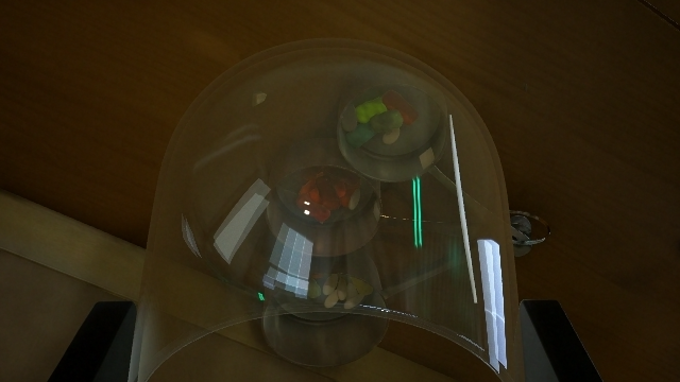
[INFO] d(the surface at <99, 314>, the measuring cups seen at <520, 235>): 29.6 cm.
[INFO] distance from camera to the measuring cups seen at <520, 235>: 36.4 cm.
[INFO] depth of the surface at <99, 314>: 11.0 cm.
